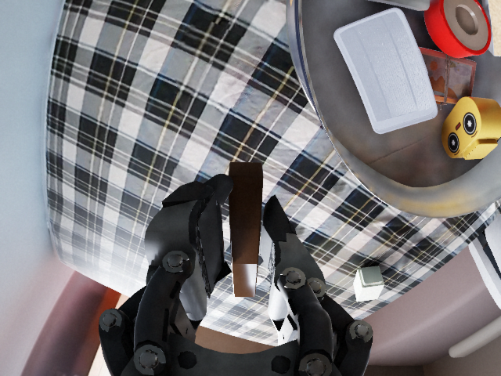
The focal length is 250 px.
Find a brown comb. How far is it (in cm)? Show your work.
Position in the image: (240, 246)
Edges: (229, 229), (260, 229)
Span in pixels = 260 − 229 = 31 px
Real span ≈ 1.4 cm
Distance from the camera = focal length × real span / span in pixels = 250 × 1.4 / 31 = 11.3 cm
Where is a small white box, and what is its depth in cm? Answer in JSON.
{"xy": [368, 289], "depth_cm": 27.1}
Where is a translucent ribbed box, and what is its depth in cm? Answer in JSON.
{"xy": [403, 92], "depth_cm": 13.4}
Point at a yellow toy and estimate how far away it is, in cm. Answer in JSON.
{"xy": [472, 140], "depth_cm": 13.3}
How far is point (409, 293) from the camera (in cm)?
127.6
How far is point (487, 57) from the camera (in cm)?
12.7
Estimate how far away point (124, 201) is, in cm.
26.4
